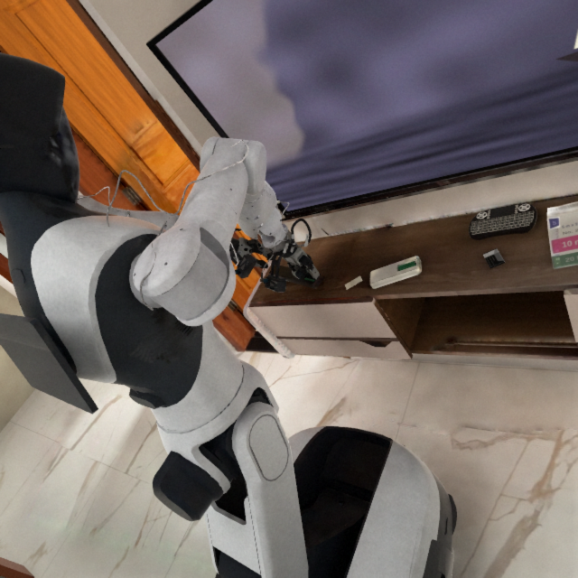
Find the distance between the surface at (261, 546) and the white air conditioner remote seen at (377, 278). Answer in millimeters. Use a full sentence. Answer: A string stretched from the surface at (261, 546) to the white air conditioner remote seen at (377, 278) would measure 690 mm.
Distance between the surface at (182, 473) and the black mini keyboard remote seen at (508, 221) please
Answer in millimeters. Use a full sentence. Answer: The distance from the surface at (182, 473) to the black mini keyboard remote seen at (508, 221) is 918 mm.
Is the cabinet drawer seen at (322, 322) nearer the camera than the black mini keyboard remote seen at (508, 221), or is it the reverse? Use a full sentence. Answer: Of the cabinet drawer seen at (322, 322) and the black mini keyboard remote seen at (508, 221), the camera is closer to the black mini keyboard remote.
how much farther is the white air conditioner remote seen at (377, 278) compared to the surface at (256, 67)
Answer in millimeters. Use a full sentence. Answer: The extra depth of the white air conditioner remote seen at (377, 278) over the surface at (256, 67) is 197 mm.
Looking at this photo, is the surface at (381, 338) farther from the camera than the surface at (182, 473)? Answer: Yes
What's the depth of the surface at (261, 546) in this frame, in millimeters? Tell me briefly. Answer: The depth at the surface at (261, 546) is 967 mm.
Give me the depth of the surface at (152, 171). Answer in millimeters. Answer in a sentence. Answer: The camera's distance to the surface at (152, 171) comes out to 2115 mm.
Which is farther out, the surface at (174, 290) or the surface at (322, 534)? Use a full sentence. Answer: Comparing how far the surface at (174, 290) and the surface at (322, 534) are from the camera, the farther is the surface at (322, 534).
